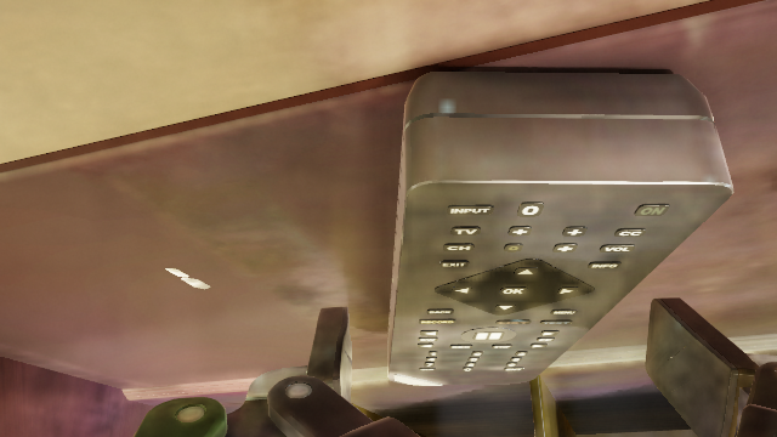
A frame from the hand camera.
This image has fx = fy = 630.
Query: Horizontal and vertical move so the jaws point at the surface at (418, 340) (cm)?
Result: Left 2.0 centimetres, down 0.9 centimetres
Query: Horizontal and vertical move so the jaws point at the surface at (12, 350) (cm)?
Result: Left 20.2 centimetres, down 6.6 centimetres
Query: Horizontal and vertical move so the jaws point at the surface at (386, 223) (cm)?
Result: Left 2.9 centimetres, up 2.5 centimetres
Query: Given the gripper's current pointing direction, how far ahead of the fingertips is the surface at (418, 340) (cm)?
Result: 0.8 centimetres
Query: how far do the fingers have to go forward to get to the surface at (386, 223)
Give it in cm.
Result: 1.1 centimetres
Query: distance from camera to the surface at (12, 350) (cm)?
Result: 29.5 centimetres
